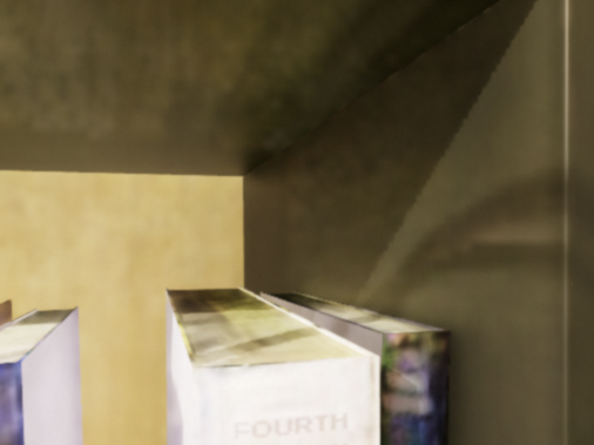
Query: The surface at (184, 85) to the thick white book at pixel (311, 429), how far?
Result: approx 0.150 metres
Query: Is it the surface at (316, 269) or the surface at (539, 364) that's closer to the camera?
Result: That's the surface at (539, 364).
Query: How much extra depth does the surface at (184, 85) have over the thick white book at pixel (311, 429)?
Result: by 0.081 metres
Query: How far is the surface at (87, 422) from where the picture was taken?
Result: Depth: 0.441 metres.
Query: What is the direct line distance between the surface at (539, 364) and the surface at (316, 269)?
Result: I'd say 0.161 metres.
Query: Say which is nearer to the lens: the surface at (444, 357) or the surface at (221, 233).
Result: The closer one is the surface at (444, 357).
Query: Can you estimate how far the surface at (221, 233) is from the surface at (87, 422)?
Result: 0.242 metres
